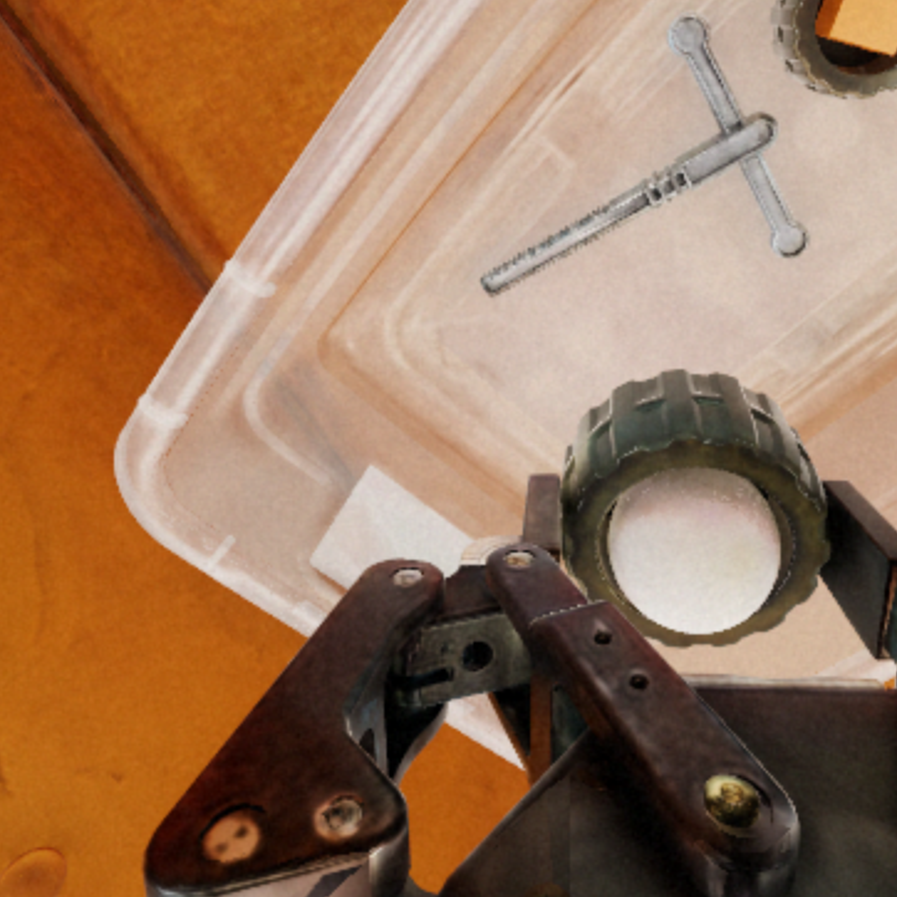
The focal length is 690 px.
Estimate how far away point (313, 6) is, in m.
0.298
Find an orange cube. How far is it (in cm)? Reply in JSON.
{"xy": [870, 21], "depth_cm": 24.6}
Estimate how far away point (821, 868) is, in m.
0.067
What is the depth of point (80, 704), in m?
0.268
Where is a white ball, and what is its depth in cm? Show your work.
Location: (692, 526)
Opposite edges: (610, 551), (779, 551)
Size in pixels = 779 - 610 = 169 px
Actual size ≈ 3.4 cm
Depth = focal length · actual size / size in pixels = 690 · 3.4 / 169 = 13.9 cm
